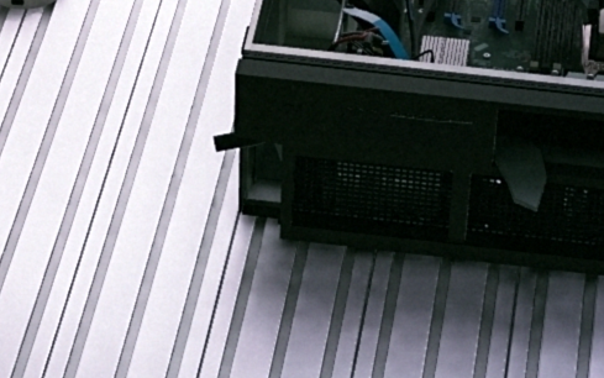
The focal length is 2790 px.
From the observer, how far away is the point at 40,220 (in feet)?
7.65

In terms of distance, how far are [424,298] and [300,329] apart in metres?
0.11

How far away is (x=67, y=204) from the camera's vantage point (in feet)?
7.71

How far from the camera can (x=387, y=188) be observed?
2281mm

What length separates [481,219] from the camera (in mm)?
2287

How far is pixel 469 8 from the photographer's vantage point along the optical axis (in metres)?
2.54

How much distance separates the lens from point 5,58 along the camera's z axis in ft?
8.21

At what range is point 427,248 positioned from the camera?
2.30 meters

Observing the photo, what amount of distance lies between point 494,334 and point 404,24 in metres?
0.39

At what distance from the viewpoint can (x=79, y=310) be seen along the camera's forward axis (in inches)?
88.41

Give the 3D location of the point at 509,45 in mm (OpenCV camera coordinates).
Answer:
(186, -129, 2494)

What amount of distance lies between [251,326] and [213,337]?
3.3cm

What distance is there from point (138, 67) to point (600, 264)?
0.48 metres

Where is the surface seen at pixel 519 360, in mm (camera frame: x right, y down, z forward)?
(172, 136, 2214)

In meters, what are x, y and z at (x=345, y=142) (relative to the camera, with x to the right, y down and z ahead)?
(0.035, -0.037, 2.239)

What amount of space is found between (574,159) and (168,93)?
1.354ft

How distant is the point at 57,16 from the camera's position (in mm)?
2554
